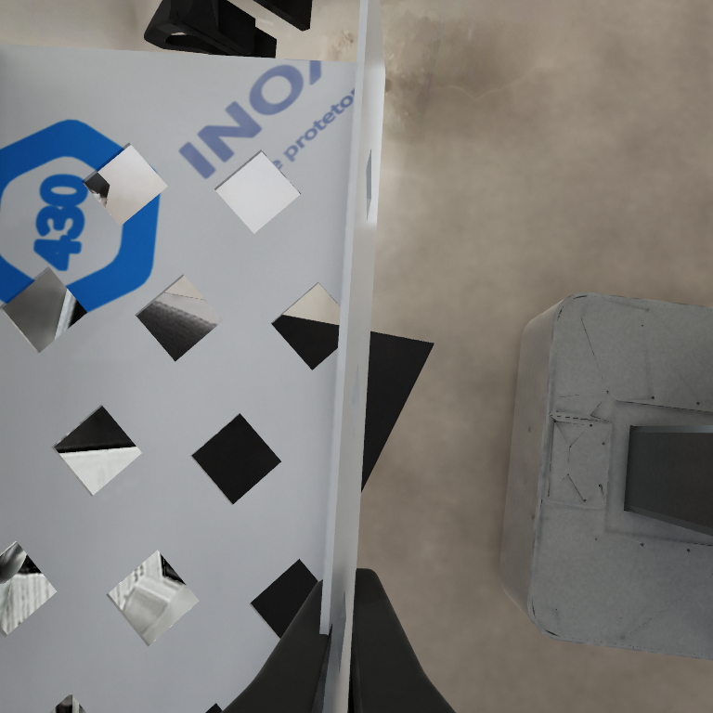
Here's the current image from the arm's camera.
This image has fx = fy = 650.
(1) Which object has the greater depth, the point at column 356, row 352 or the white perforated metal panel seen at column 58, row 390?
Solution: The white perforated metal panel seen at column 58, row 390.
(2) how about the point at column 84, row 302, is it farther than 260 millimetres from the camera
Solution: No.
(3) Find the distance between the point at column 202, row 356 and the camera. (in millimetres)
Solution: Approx. 136 millimetres.
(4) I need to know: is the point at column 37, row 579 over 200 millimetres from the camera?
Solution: Yes.
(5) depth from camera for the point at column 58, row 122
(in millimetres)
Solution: Approx. 142 millimetres.
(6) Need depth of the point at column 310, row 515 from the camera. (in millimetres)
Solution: Approx. 132 millimetres.
